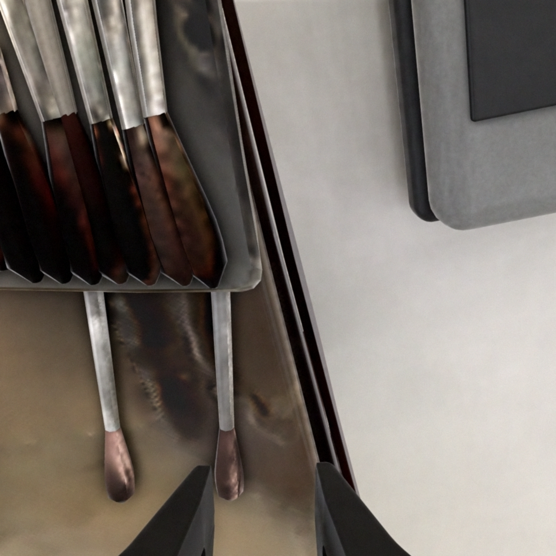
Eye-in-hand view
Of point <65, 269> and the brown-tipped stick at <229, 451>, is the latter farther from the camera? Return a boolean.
True
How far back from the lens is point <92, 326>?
10.9 cm.
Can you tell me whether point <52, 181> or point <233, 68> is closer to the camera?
Point <52, 181>.
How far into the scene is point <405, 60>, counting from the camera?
68.5 cm.
